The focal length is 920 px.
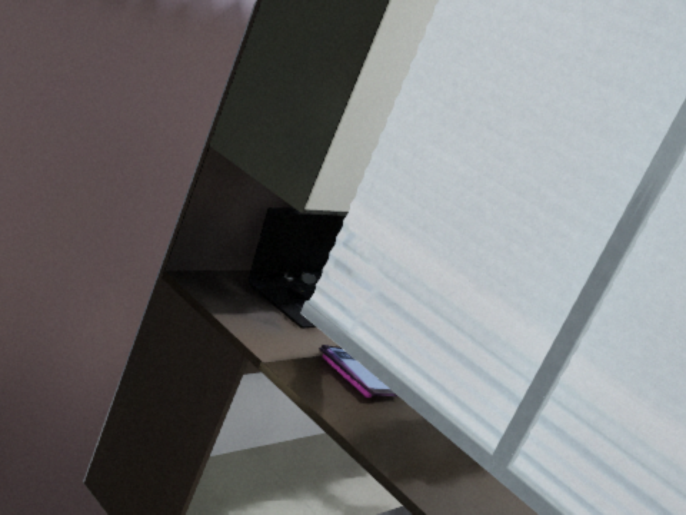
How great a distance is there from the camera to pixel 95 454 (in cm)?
289.5

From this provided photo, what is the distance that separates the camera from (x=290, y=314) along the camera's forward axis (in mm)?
2707

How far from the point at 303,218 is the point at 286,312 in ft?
1.110

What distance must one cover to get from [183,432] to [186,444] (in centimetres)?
3.3

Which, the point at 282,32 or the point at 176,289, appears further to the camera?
the point at 176,289

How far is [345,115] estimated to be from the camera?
2221mm

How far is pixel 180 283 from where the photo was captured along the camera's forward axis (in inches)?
103.44

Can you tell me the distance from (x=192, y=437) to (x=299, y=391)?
43.4 centimetres

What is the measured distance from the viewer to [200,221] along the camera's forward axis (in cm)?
266.1

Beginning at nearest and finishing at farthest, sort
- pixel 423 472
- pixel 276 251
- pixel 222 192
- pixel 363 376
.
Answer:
1. pixel 423 472
2. pixel 363 376
3. pixel 222 192
4. pixel 276 251

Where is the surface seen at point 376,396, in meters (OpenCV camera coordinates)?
(0.090, 0.375, 2.476)

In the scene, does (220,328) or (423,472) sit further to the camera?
(220,328)

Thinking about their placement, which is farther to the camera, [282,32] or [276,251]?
[276,251]

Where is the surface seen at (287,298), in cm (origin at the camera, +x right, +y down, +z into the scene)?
(-16.8, 12.4, 279.9)

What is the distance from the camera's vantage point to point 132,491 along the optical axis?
9.074 ft

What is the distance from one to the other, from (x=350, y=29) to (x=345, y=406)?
3.088 feet

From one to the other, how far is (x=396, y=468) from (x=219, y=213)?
3.116 ft

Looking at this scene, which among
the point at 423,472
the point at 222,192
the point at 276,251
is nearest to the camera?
the point at 423,472

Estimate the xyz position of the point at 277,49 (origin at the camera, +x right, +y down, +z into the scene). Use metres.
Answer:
(-0.168, -0.536, 2.363)

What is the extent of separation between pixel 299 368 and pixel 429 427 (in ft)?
1.236

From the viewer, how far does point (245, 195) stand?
273.3 centimetres

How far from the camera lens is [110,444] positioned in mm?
2839

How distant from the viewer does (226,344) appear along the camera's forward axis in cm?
248.9
